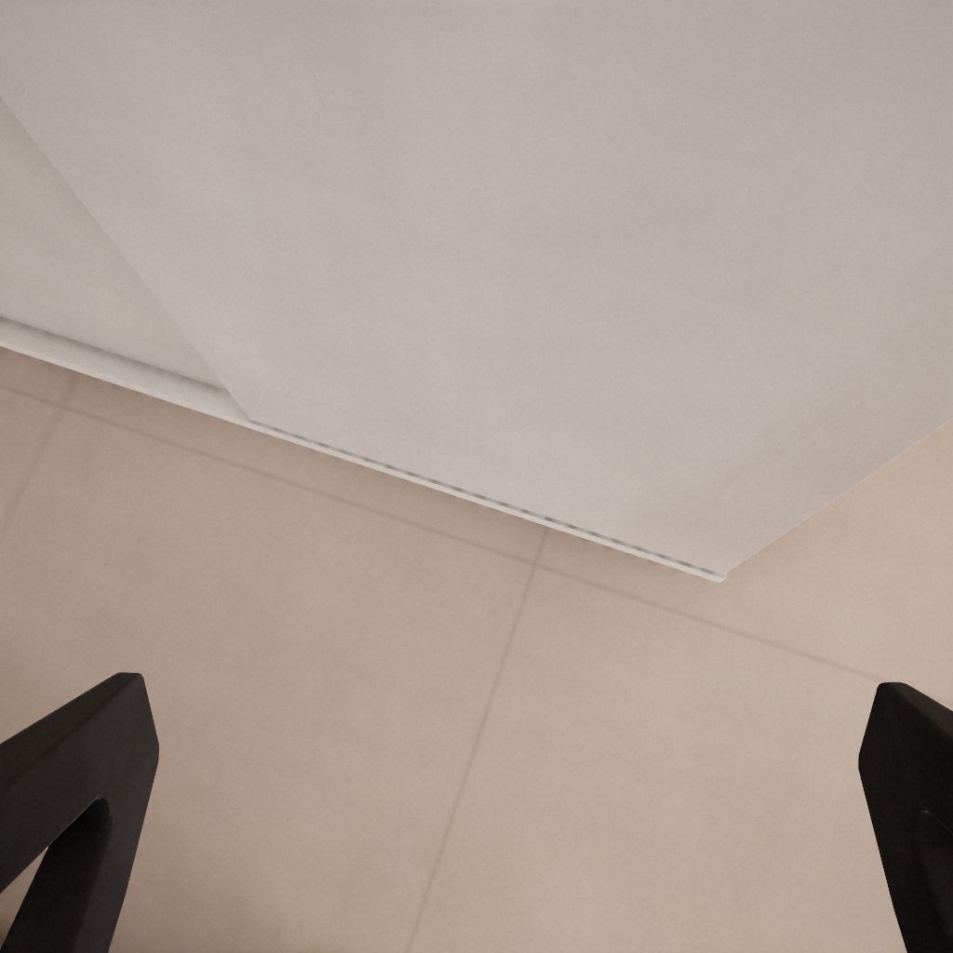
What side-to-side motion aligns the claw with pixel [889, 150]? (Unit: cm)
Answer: 9.4 centimetres to the right
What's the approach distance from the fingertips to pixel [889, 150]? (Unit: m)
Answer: 0.152 metres
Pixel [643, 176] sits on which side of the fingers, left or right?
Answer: right
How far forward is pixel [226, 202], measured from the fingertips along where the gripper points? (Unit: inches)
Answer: 11.6 inches
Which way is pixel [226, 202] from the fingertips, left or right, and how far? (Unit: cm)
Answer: 11.2 centimetres to the left
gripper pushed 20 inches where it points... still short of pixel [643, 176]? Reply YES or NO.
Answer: NO
